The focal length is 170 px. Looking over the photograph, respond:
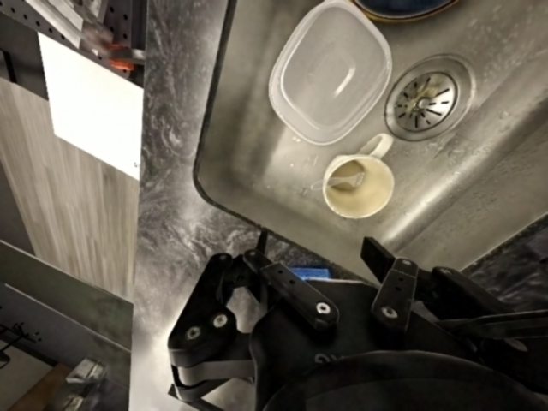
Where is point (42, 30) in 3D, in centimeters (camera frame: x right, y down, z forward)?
(-43.0, -32.5, 30.8)

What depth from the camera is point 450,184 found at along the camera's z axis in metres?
0.288

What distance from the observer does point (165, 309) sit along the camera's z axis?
1.356ft

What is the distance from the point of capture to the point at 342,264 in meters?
0.274

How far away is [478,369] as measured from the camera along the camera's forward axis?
32 mm

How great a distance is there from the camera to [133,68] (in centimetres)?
29.8

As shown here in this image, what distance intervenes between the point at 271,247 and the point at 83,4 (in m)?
0.492

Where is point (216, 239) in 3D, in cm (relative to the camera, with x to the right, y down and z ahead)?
(-9.8, 5.8, 28.3)

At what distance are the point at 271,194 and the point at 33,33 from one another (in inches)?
22.26

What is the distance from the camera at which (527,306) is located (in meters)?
0.215

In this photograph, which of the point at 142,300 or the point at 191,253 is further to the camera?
the point at 142,300

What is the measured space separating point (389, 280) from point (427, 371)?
0.060 m

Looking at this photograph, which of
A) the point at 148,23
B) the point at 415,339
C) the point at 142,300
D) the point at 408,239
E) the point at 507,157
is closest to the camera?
the point at 415,339

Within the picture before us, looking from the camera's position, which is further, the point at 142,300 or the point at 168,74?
the point at 142,300

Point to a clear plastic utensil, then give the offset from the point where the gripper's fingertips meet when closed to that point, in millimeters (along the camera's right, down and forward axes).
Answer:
(324, 185), offset (31, -60, 62)

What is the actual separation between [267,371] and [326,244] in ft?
0.886

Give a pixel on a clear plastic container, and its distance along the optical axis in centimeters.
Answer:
[346, 42], 21.4 centimeters

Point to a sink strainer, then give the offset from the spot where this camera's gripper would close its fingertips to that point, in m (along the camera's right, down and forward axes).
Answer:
(413,108), offset (0.208, -0.204, 0.126)

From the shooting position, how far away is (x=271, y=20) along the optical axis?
24.6cm

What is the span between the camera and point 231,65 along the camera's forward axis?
0.215 meters
